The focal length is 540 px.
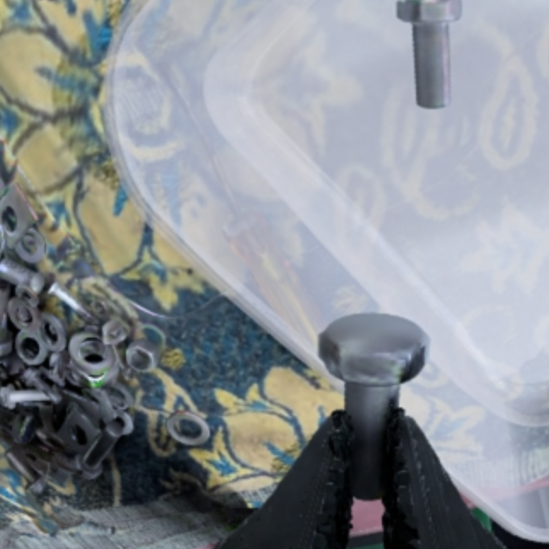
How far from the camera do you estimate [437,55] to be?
16.3cm

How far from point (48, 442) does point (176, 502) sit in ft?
0.293

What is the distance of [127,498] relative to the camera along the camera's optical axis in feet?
1.079

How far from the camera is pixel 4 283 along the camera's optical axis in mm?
253

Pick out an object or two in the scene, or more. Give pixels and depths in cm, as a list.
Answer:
- washer [98,367]: 26.5 cm
- hex bolt [360,345]: 8.2 cm

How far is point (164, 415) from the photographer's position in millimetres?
284

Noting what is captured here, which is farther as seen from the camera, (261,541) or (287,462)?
(287,462)

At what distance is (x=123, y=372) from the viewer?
266mm

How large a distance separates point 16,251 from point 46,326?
4.3cm

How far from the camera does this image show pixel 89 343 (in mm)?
265

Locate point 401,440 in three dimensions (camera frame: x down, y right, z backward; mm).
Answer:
(26, 19, -80)

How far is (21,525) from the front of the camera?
1.243 ft

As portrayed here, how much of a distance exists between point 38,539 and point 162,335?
0.274 m

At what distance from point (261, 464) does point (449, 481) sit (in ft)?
0.768

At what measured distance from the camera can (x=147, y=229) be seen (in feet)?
0.770

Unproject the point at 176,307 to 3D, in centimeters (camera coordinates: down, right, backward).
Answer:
(1.5, -4.6, -25.1)
